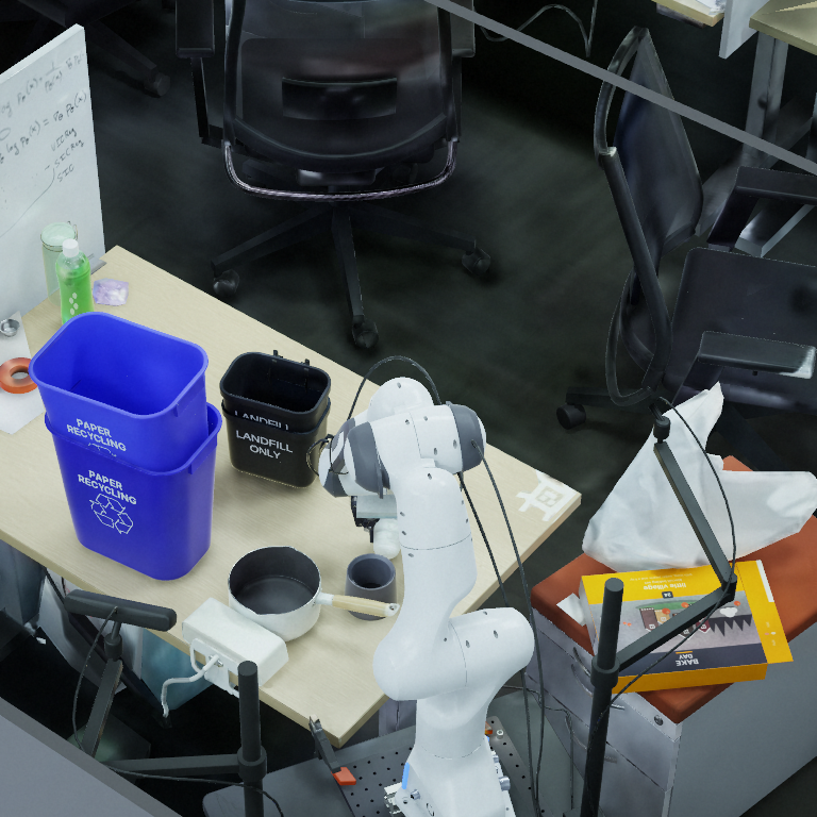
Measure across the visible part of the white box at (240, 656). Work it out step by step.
Physical size ≈ 18.6 cm
Opposite edges: (182, 622), (272, 675)
Size in pixels = √((272 − 182)² + (675 − 622)²) = 104 px
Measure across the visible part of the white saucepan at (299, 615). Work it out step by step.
Physical size ≈ 12.7 cm
Opposite edges: (286, 641), (321, 577)
Size in pixels = √((321 − 286)² + (641 − 577)²) = 73 px
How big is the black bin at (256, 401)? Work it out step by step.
Physical size ≈ 19.9 cm
Opposite edges: (225, 373), (327, 403)
Size in pixels = √((327 − 225)² + (403 − 373)²) = 106 px
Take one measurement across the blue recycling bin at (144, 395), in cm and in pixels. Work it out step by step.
Physical size ≈ 31.5 cm
Opposite edges: (37, 352), (207, 421)
Size in pixels = √((207 − 37)² + (421 − 352)²) = 183 px
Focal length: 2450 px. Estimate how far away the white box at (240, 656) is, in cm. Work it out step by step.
Distance from the camera = focal length × physical size / size in pixels = 2450 × 18.6 / 104 = 438.2 cm
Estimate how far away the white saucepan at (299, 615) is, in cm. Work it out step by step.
Distance from the camera = focal length × physical size / size in pixels = 2450 × 12.7 / 73 = 426.2 cm
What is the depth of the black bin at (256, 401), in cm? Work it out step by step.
Distance from the camera = focal length × physical size / size in pixels = 2450 × 19.9 / 106 = 460.0 cm
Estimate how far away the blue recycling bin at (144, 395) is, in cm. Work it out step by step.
Distance from the camera = focal length × physical size / size in pixels = 2450 × 31.5 / 183 = 421.7 cm
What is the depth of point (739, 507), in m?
4.595
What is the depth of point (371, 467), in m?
3.720
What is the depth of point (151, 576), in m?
4.387
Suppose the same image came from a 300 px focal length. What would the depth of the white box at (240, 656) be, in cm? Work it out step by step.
Distance from the camera = focal length × physical size / size in pixels = 300 × 18.6 / 104 = 53.7 cm
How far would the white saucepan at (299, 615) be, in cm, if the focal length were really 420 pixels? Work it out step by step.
Distance from the camera = focal length × physical size / size in pixels = 420 × 12.7 / 73 = 73.1 cm
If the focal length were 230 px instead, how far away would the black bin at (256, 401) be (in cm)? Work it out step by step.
Distance from the camera = focal length × physical size / size in pixels = 230 × 19.9 / 106 = 43.2 cm
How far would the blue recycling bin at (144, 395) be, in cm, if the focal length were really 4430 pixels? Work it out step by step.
Distance from the camera = focal length × physical size / size in pixels = 4430 × 31.5 / 183 = 762.5 cm
